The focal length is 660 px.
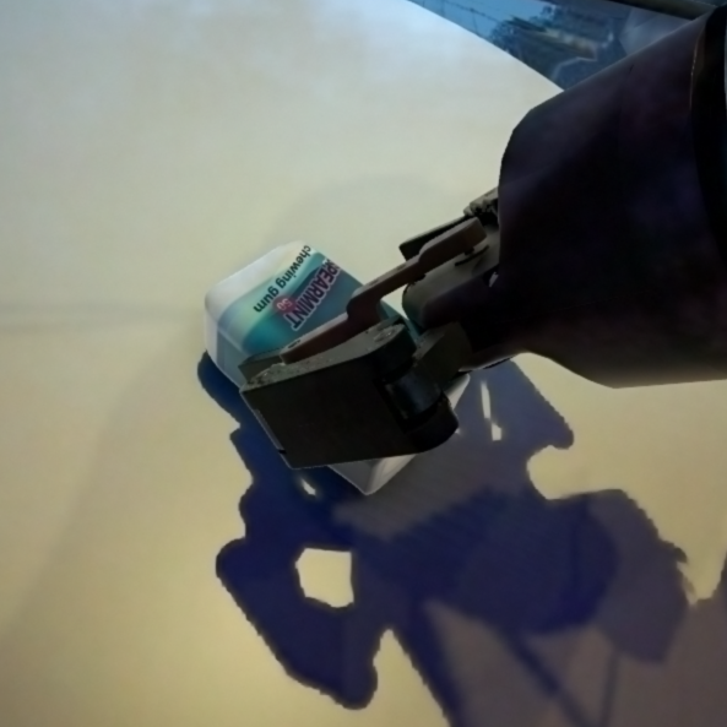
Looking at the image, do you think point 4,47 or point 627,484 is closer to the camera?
point 627,484

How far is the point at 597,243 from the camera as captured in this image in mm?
128

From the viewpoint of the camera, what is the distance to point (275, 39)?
1.535 ft

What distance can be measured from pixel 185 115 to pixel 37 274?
150 mm

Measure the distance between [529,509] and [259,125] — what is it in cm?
27.1

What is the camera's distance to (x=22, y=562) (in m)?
0.206

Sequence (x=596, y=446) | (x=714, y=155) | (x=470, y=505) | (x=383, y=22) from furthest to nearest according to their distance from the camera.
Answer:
1. (x=383, y=22)
2. (x=596, y=446)
3. (x=470, y=505)
4. (x=714, y=155)

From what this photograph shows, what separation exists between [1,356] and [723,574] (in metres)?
0.286

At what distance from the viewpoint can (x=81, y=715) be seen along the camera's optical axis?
183 mm

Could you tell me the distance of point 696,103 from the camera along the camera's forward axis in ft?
0.373

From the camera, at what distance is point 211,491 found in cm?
23.3

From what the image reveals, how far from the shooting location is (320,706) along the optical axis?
195mm

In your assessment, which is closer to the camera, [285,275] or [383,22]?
[285,275]

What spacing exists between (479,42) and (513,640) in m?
0.468

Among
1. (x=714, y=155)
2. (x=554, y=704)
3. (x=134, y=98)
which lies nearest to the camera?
(x=714, y=155)

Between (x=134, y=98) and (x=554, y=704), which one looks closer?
(x=554, y=704)

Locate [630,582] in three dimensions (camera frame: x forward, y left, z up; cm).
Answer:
(24.0, -9.6, -7.9)

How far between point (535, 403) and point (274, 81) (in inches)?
10.97

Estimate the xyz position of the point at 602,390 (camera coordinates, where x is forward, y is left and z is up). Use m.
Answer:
(0.301, -0.108, -0.012)

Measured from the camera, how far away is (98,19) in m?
0.441

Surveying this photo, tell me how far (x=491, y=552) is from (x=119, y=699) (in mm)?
128

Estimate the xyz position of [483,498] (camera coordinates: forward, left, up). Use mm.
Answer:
(252, -45, -51)

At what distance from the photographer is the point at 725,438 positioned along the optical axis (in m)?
0.296
